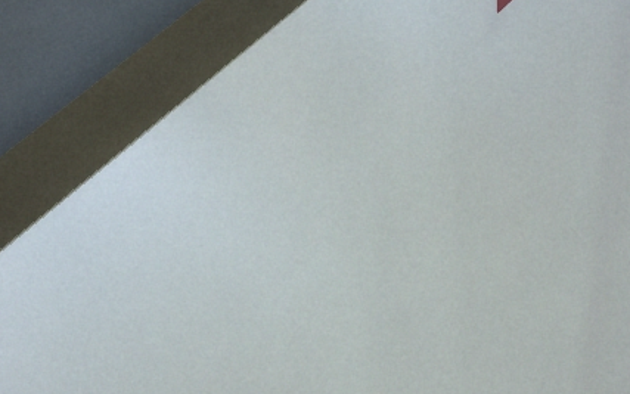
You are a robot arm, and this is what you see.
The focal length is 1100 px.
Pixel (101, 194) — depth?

198 mm

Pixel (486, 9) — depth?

272 mm

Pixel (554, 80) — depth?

323 mm

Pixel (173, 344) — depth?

240 mm

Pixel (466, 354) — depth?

381 mm

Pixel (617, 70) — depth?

356 mm

